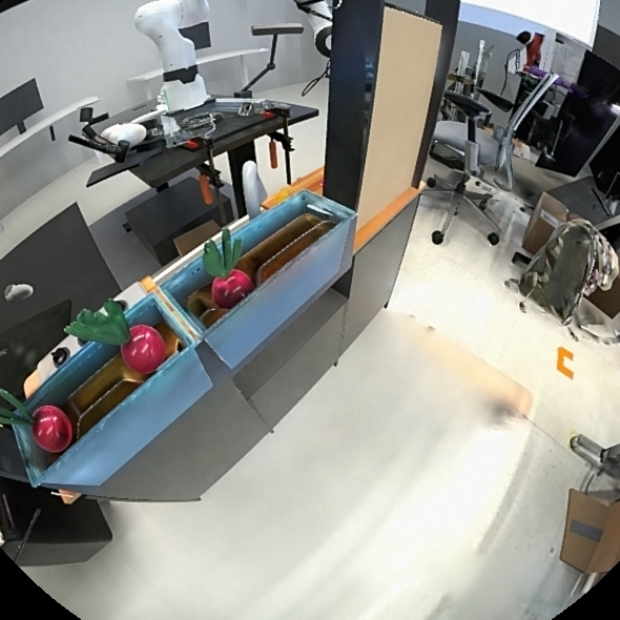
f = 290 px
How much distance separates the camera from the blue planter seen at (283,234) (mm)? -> 392
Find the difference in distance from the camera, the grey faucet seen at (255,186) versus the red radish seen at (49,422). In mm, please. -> 165
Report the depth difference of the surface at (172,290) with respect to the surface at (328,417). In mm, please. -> -606
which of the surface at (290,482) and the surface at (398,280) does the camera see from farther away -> surface at (398,280)
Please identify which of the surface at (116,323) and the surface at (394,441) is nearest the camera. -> surface at (116,323)
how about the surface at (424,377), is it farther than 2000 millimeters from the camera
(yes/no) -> no
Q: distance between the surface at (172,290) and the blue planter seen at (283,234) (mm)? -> 169
